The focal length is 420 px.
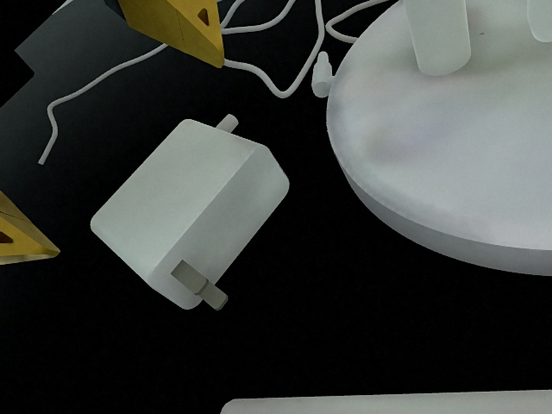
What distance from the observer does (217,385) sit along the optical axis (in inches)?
5.46

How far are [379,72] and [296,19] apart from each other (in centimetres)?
11.0

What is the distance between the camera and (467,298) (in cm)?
12.0

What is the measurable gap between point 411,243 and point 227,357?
0.239 feet

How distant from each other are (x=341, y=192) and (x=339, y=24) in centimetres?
11.9

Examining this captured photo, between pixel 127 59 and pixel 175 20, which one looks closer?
pixel 175 20

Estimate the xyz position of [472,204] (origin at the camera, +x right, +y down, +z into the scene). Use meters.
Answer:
(0.055, -0.001, 0.119)

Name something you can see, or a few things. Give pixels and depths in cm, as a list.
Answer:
- white plug adapter (185, 222): 14.6 cm

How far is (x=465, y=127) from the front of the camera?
0.444ft

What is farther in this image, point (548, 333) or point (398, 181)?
point (398, 181)

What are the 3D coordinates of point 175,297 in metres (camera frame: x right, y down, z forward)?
(-0.036, 0.033, 0.151)

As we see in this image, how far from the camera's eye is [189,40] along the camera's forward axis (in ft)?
0.566

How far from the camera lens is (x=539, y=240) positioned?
10.5cm

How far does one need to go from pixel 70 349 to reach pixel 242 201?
99mm

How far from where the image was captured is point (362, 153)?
148 millimetres

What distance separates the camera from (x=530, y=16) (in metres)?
0.121

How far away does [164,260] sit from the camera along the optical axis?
0.465ft

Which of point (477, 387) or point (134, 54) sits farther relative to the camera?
point (134, 54)
